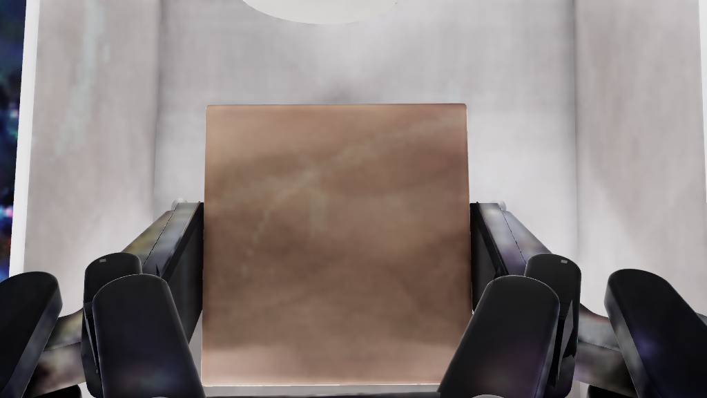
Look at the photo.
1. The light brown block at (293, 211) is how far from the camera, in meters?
0.140 m
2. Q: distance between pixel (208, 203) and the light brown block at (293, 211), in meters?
0.018 m
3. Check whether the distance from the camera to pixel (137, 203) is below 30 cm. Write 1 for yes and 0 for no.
1
